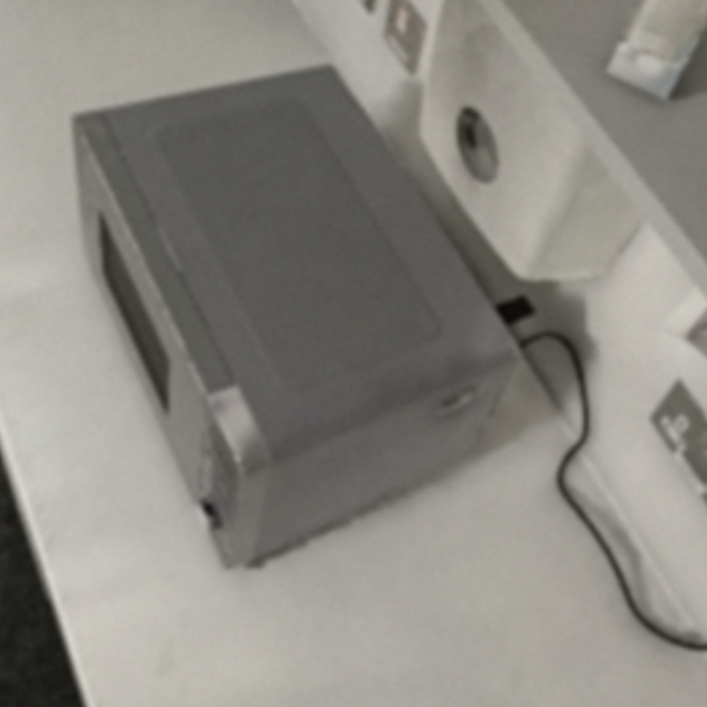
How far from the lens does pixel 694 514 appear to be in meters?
1.033

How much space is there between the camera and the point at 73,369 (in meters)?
1.193

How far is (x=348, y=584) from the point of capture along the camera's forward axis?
1.097 m

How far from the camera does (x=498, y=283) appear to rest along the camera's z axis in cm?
126.4

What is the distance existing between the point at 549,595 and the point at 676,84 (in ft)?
2.269

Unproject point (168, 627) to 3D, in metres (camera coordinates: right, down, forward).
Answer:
(-0.171, 0.259, 1.059)

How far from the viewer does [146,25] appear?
1501 mm

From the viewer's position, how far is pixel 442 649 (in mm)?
1072

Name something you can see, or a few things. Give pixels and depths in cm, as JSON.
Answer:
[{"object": "microwave", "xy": [267, 213], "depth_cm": 101.6}]

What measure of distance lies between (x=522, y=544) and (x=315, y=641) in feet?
0.809

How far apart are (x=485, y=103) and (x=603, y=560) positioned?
55.1 cm

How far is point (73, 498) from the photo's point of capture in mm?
1117

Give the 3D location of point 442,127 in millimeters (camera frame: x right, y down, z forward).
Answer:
(91, -233, 998)

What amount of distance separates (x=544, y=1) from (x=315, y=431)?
446mm

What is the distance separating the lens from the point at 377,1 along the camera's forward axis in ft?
4.322
